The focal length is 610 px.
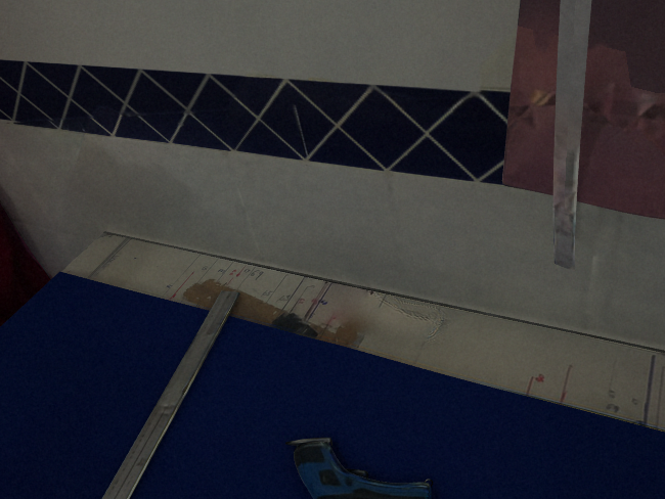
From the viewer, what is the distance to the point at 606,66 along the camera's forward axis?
52.6 cm

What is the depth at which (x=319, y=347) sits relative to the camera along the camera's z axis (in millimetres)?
983

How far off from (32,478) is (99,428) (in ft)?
0.36

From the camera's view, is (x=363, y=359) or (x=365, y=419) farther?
(x=363, y=359)

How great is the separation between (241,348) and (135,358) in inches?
7.35

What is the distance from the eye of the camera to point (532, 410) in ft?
2.71

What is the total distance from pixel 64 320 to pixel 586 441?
35.91 inches

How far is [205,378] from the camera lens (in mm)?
978

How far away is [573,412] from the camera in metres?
0.81

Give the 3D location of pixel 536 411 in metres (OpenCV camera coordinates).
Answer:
(0.278, 0.221, 0.823)

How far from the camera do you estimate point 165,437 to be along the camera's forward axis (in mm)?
908

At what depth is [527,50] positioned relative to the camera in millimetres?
553

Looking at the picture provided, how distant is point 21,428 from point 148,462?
246mm

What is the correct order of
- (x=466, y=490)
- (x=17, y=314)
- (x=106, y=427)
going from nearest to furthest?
(x=466, y=490) < (x=106, y=427) < (x=17, y=314)

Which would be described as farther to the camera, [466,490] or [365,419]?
[365,419]

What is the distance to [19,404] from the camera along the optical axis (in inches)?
39.83

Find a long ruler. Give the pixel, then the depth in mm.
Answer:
(127, 474), 863 mm

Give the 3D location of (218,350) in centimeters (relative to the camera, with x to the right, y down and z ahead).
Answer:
(-18.9, 16.8, 102.0)
